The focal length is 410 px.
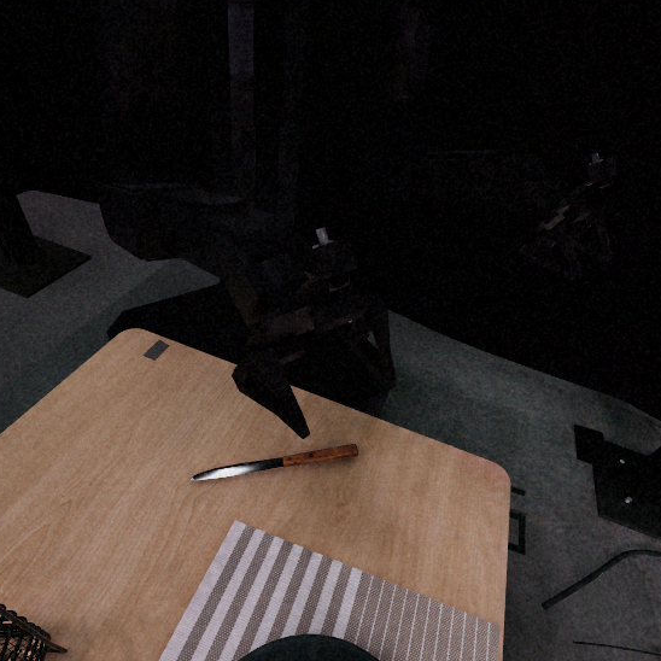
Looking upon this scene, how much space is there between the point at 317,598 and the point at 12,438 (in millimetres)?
393

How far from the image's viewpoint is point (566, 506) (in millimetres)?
1165

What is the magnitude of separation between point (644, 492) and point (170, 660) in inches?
54.42

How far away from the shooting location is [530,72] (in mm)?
890

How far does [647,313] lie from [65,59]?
1860mm

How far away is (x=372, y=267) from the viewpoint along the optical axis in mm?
1381

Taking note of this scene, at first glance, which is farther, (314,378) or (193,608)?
(314,378)

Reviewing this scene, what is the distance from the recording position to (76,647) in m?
0.356

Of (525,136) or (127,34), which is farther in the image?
(525,136)

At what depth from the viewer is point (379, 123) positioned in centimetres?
77.6

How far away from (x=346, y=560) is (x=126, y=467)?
10.75 inches

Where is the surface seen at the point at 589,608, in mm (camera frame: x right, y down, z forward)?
(654, 701, 963)

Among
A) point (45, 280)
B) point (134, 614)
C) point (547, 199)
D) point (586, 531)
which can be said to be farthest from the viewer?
point (45, 280)

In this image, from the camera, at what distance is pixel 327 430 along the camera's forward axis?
551mm

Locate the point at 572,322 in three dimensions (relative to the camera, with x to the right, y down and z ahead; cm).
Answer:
(71.0, -2.0, 116.7)

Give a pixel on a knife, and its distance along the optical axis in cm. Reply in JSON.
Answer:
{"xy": [352, 451], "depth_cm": 51.9}

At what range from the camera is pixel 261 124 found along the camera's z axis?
31.41 inches

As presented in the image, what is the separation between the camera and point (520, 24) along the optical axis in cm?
85.7
